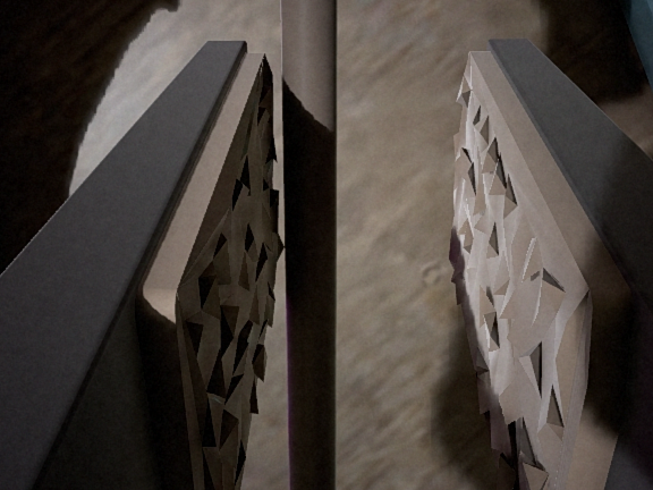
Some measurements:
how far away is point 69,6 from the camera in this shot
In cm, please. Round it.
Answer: 20 centimeters.
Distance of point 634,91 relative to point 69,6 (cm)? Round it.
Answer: 15 centimeters.
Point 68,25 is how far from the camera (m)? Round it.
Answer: 0.20 meters.
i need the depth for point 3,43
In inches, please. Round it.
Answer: 8 inches.
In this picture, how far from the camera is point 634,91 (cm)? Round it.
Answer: 20 centimeters.
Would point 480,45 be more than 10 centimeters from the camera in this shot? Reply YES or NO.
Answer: YES.
